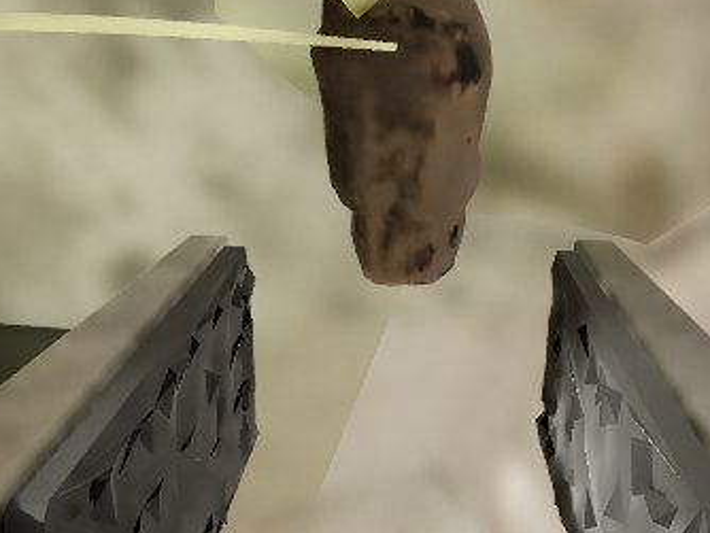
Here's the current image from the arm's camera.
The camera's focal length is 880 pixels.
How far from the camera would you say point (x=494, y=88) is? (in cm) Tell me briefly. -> The depth is 12.6 cm.
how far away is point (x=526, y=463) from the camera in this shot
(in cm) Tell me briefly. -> About 13.7 cm.
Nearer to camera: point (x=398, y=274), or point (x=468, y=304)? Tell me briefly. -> Point (x=398, y=274) is closer to the camera.
